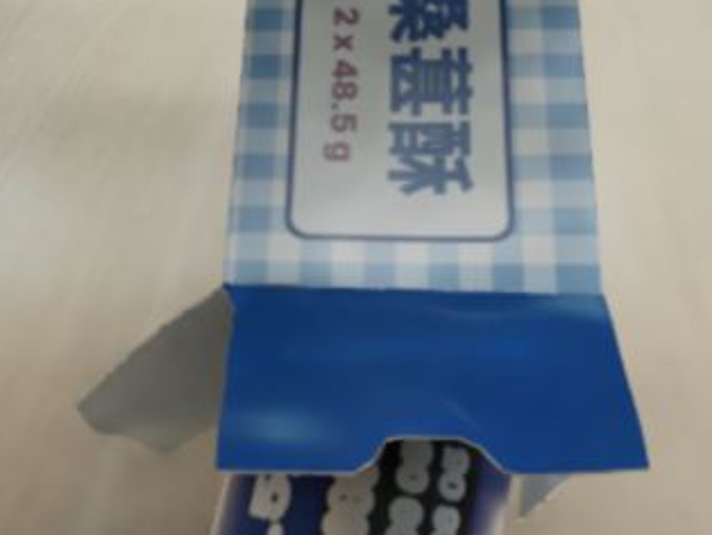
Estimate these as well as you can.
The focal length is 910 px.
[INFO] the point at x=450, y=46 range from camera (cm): 15
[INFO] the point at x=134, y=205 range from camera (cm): 28
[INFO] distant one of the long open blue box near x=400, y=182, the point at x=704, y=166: point at x=704, y=166
